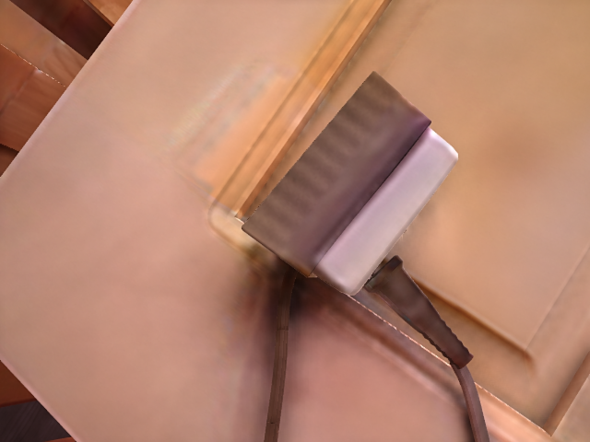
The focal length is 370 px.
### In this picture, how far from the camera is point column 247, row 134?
approx. 20.6 cm

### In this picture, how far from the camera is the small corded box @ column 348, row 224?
approx. 15.0 cm

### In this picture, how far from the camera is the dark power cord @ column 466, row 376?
approx. 15.7 cm

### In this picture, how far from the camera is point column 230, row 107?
approx. 21.1 cm

